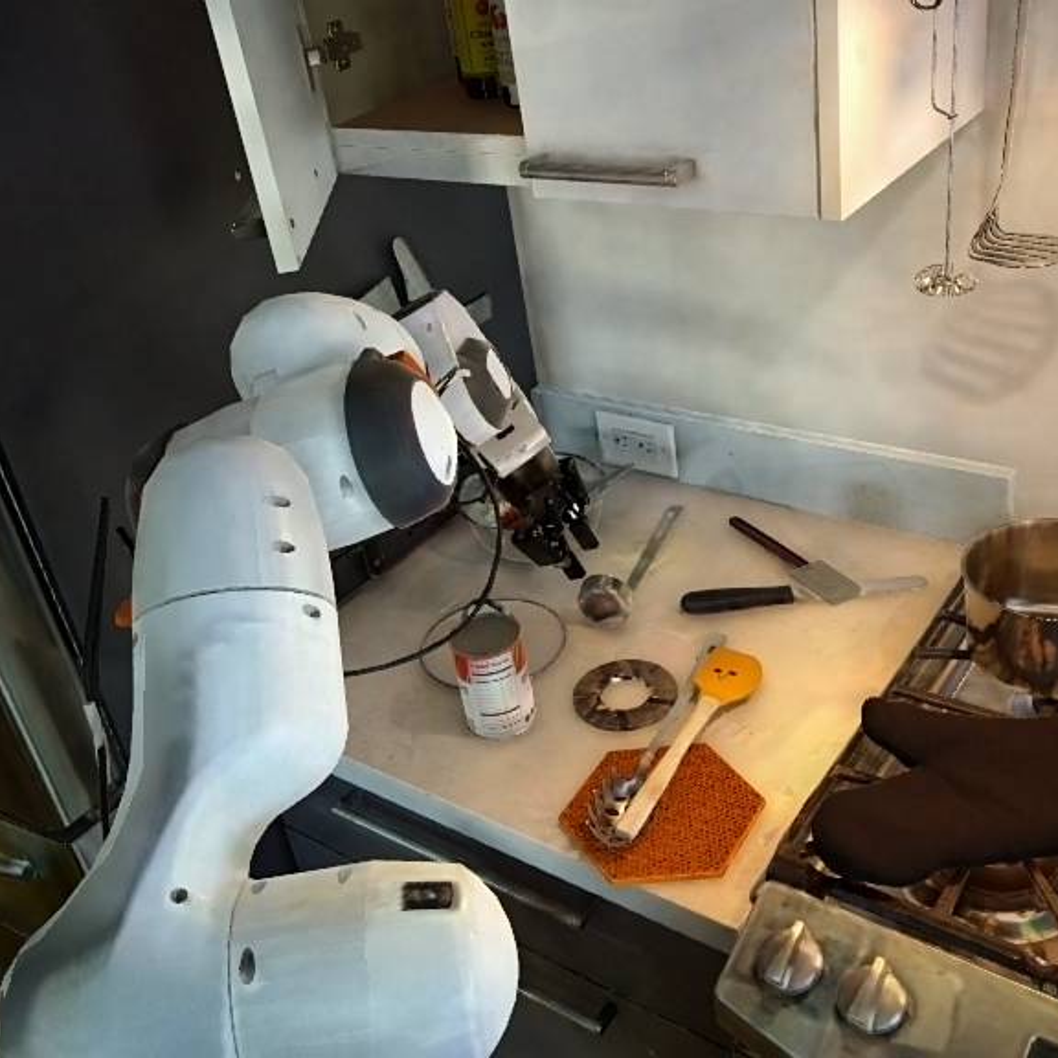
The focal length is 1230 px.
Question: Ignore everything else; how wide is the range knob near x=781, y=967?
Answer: 55 millimeters

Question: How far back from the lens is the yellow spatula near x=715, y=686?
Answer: 1273 millimeters

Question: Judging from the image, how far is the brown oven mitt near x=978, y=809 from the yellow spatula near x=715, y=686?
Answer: 330 millimeters

